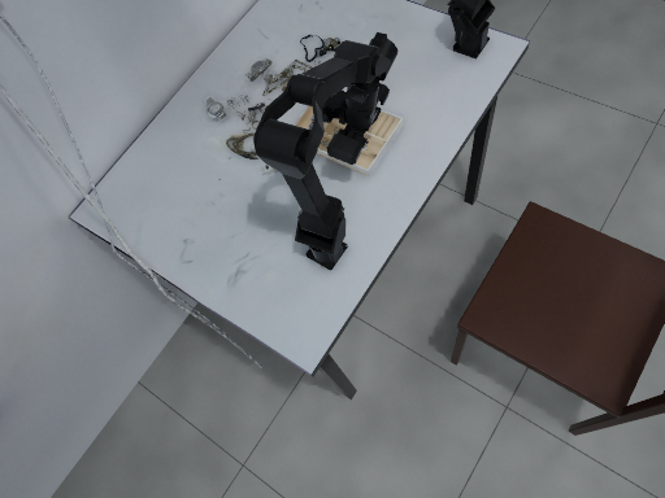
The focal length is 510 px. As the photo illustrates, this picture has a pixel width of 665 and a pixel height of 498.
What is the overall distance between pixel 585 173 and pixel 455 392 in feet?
3.052

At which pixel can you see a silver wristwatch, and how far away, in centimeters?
[256,68], 127.4 centimeters

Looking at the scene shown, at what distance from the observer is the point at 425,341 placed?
5.532ft

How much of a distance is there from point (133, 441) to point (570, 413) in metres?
1.408

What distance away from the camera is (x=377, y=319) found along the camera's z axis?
5.717 ft

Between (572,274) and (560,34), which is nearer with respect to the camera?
(572,274)

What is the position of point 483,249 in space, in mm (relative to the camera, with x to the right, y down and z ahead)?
(532, 2, 1784)

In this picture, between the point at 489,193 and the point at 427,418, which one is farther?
the point at 489,193

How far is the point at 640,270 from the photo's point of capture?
1.235 metres

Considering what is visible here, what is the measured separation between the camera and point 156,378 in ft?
5.851

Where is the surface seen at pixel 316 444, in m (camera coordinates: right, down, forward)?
(-0.051, 0.620, 1.610)

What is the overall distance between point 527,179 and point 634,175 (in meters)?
0.361

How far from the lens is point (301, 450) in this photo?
5.279ft

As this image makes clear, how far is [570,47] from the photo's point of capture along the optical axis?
2.076 metres

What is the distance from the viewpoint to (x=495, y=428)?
5.073 feet

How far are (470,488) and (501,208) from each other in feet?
3.091

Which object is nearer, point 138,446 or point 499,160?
point 138,446

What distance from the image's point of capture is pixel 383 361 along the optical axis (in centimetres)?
168.2

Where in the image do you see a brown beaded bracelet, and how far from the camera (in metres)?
(235, 143), 1.202 metres
